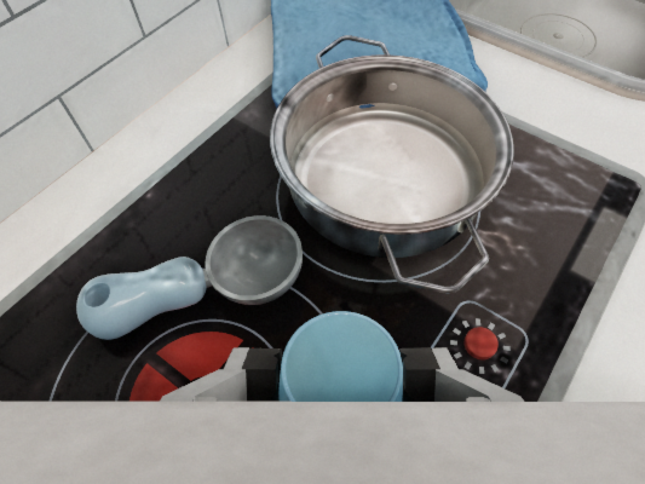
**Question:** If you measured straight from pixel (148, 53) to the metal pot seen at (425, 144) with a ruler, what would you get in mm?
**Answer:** 141

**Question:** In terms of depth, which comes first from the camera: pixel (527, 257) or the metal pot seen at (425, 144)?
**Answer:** pixel (527, 257)

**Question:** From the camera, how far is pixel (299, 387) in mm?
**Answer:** 130

